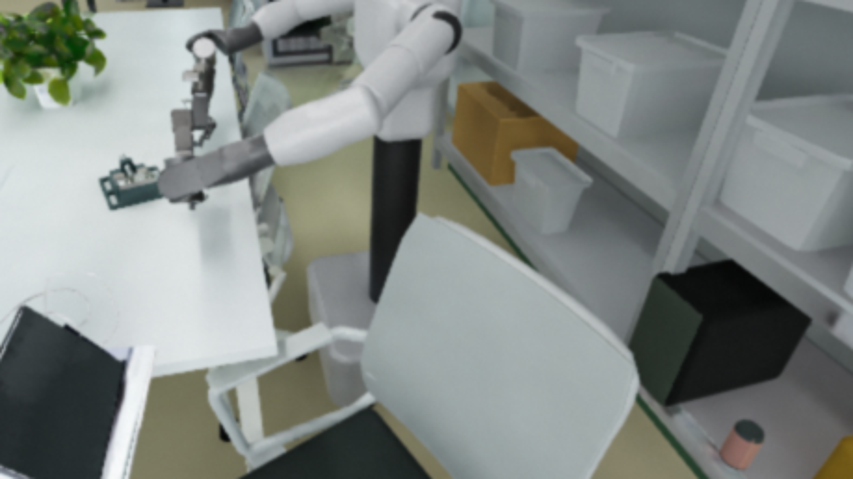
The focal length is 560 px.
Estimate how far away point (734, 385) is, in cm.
146.1
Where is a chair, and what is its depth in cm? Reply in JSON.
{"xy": [480, 362], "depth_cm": 85.5}
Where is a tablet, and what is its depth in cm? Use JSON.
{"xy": [36, 383], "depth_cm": 58.9}
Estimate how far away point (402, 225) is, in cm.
153.4
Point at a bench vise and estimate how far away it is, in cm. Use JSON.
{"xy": [138, 192], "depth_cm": 124.1}
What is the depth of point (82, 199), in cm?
126.6
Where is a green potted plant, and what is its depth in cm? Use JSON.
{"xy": [21, 60], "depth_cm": 158.7}
